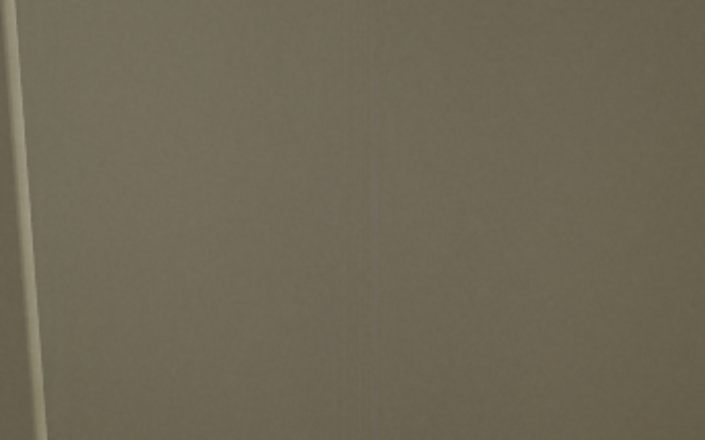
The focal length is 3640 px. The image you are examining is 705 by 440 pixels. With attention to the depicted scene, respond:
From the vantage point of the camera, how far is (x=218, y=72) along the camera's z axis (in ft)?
0.882

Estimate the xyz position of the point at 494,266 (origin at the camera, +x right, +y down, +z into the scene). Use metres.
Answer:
(0.011, 0.004, 0.286)

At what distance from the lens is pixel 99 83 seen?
0.274 meters

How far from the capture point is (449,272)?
288 millimetres

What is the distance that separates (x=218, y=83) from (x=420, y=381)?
0.038 m

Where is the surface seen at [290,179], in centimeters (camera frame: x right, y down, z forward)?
(-0.5, -0.3, 27.2)

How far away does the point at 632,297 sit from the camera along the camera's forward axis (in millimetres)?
282

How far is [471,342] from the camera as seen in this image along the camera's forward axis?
0.291 meters

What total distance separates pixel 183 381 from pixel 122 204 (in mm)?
17

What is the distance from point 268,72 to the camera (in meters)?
0.267

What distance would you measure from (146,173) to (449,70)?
24 millimetres

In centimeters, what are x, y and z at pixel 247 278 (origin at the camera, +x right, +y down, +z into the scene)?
(-0.8, 0.5, 28.0)

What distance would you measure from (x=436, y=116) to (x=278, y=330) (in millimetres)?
21

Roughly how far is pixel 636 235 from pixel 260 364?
0.103 ft

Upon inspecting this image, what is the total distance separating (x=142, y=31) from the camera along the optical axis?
0.269m

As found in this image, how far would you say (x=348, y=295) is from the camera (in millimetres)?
282

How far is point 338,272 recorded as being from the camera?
10.96 inches
